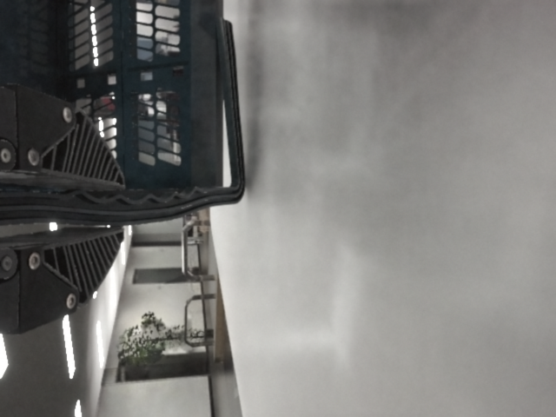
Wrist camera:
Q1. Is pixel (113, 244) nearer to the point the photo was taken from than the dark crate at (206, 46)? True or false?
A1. true

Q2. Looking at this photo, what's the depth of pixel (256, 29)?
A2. 25.4 centimetres

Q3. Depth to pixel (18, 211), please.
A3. 15.5 centimetres

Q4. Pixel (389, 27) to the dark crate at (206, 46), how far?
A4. 22.2 centimetres

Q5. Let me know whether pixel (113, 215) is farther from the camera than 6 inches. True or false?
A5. true

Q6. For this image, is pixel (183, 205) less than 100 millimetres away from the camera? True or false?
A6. false

